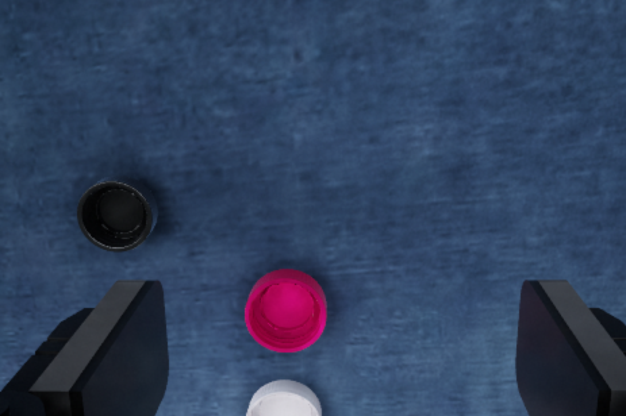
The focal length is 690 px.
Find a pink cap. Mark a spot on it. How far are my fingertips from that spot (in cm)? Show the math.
Where the fingertips would meet: pixel (341, 330), depth ≈ 12.4 cm
Pink cap: pixel (269, 320), depth ≈ 29.2 cm
Forward = object depth − fingertip depth = 29.2 − 12.4 = 16.8 cm
Right of the fingertips ≈ -3.1 cm
Down from the fingertips ≈ 3.2 cm
Distance = √(forward² + right² + down²) = √(16.8² + (-3.1)² + 3.2²) = 17.4 cm
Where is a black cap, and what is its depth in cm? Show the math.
Position in the image: (111, 219)
Edge pixels: (90, 241), (145, 186)
Apparent size = √((145 − 90)² + (241 − 186)²) = 78 px
Physical size ≈ 3.1 cm
Depth = focal length × physical size / apparent size = 690 × 3.1 / 78 = 27.4 cm
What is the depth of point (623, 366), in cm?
9.1
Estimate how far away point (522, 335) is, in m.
0.122
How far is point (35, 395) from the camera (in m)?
0.086
